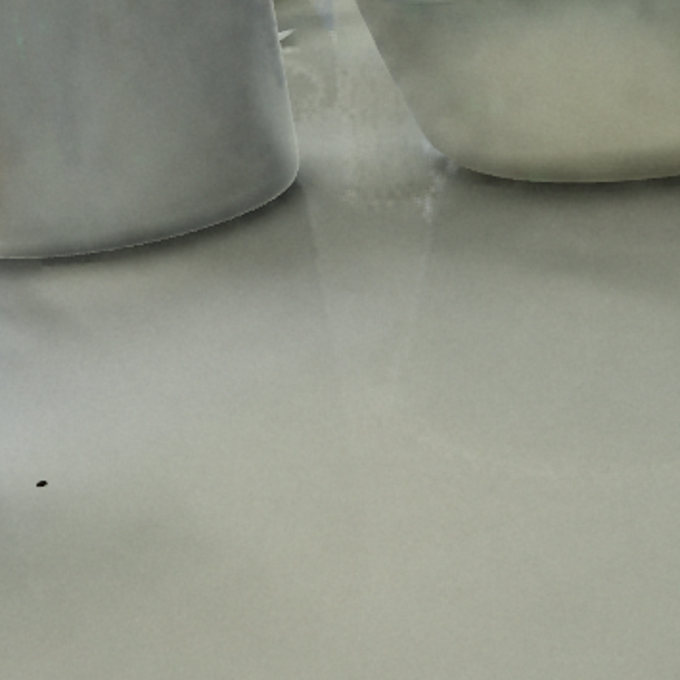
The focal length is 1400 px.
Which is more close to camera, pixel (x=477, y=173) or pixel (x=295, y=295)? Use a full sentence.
Of pixel (x=295, y=295) and pixel (x=477, y=173), the one nearer the lens is pixel (x=295, y=295).
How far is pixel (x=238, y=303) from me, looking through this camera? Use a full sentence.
The z-distance from the camera to pixel (x=238, y=303) is 26.6 centimeters.
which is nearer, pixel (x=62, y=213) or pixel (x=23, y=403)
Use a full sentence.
In the depth comparison of pixel (x=62, y=213) and pixel (x=23, y=403), the closer one is pixel (x=23, y=403).
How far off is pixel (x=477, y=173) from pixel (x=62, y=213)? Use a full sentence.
Pixel (x=62, y=213) and pixel (x=477, y=173) sit about 9.6 centimeters from each other.
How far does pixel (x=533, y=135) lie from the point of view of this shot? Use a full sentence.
The estimated depth of pixel (x=533, y=135) from the camera is 29.3 centimeters.
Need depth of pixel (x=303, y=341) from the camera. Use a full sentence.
In this image, the depth of pixel (x=303, y=341) is roughly 24.1 centimeters.
